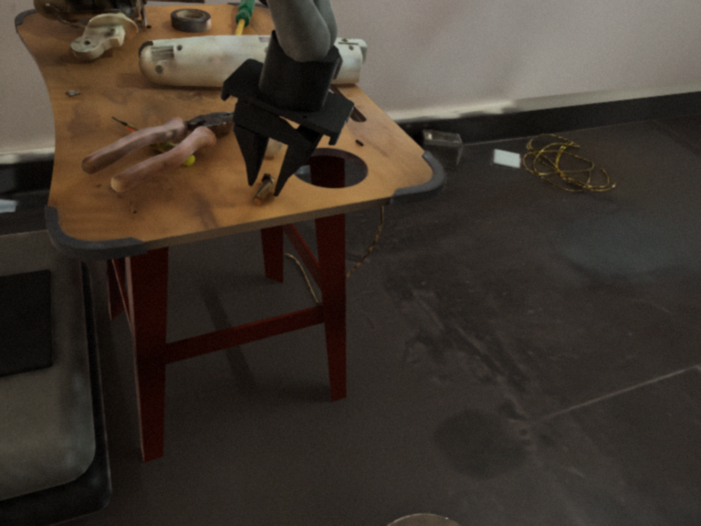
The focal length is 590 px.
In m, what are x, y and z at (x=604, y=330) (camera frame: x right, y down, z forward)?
(0.531, 0.140, 1.231)

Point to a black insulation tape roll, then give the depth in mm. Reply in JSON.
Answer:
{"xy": [187, 22], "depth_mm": 858}

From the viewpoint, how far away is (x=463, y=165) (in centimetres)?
170.0

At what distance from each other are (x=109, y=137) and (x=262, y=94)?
8.92 inches

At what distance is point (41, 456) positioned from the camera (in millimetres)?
697

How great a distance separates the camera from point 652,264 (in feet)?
4.69

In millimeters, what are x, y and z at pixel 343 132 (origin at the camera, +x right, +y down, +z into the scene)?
(-8, -150, 682)

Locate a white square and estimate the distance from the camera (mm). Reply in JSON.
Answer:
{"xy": [501, 160], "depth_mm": 1741}

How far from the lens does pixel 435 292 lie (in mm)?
1264

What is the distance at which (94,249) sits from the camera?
0.48m

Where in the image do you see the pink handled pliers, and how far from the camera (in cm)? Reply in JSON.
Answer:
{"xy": [148, 167], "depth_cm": 52.8}

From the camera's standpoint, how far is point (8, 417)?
0.72 m

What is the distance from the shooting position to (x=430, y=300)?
1.24 m

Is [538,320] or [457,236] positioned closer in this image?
[538,320]

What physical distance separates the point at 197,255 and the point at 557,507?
0.84m

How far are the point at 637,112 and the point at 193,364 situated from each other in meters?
1.77

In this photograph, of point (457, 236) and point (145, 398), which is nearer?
point (145, 398)

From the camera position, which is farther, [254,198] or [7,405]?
[7,405]

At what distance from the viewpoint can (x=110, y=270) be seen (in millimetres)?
1015

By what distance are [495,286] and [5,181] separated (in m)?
1.10
